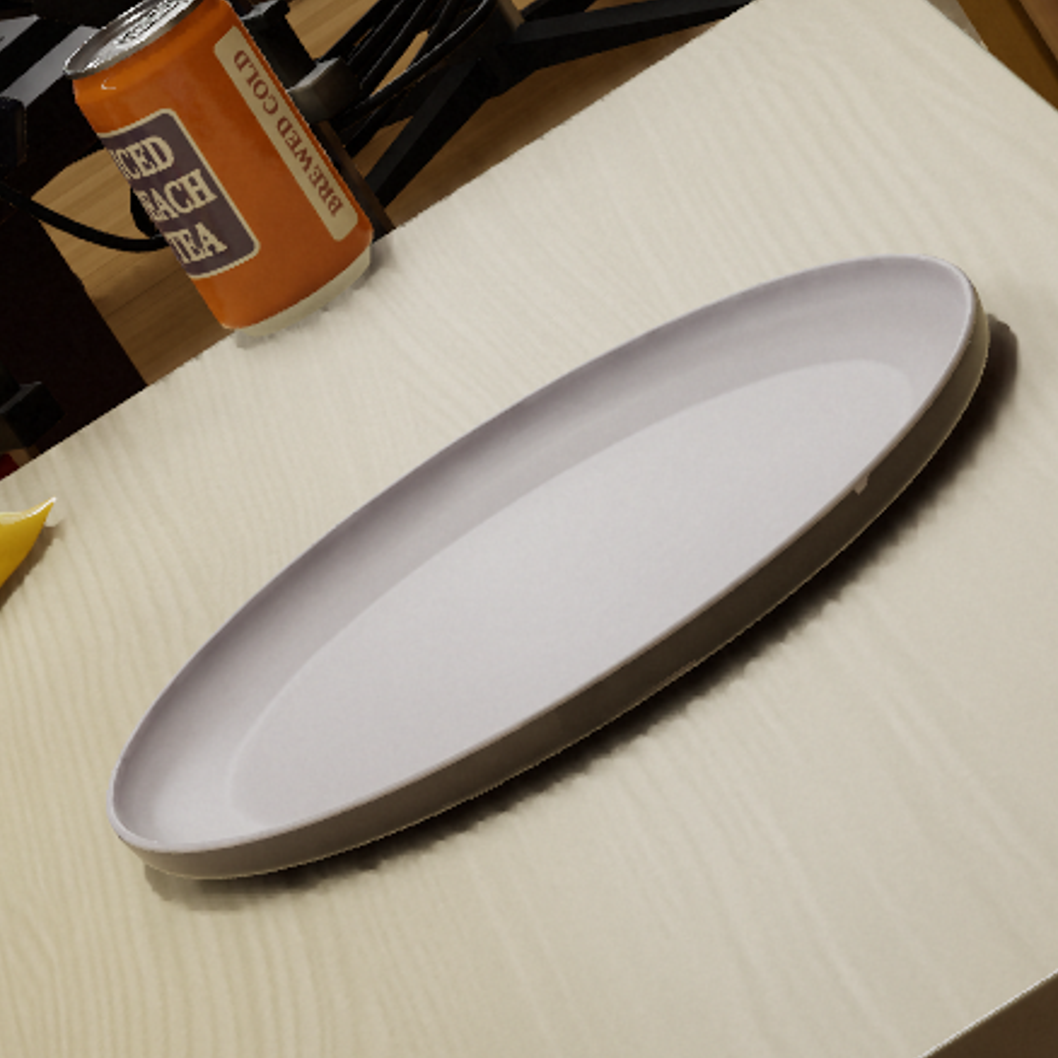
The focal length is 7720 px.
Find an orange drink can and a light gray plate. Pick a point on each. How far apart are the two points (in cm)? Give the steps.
Orange drink can: at (179, 150), depth ≈ 242.0 cm
Light gray plate: at (380, 643), depth ≈ 206.4 cm
Offset in the image plane ≈ 15.2 cm
Depth offset = 242.0 - 206.4 = 35.6 cm
Straight-line distance = √(offset in the image plane² + depth offset²) = √(15.2² + 35.6²) = 38.7 cm
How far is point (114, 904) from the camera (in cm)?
201.0
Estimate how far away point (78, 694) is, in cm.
220.8
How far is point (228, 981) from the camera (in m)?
1.900
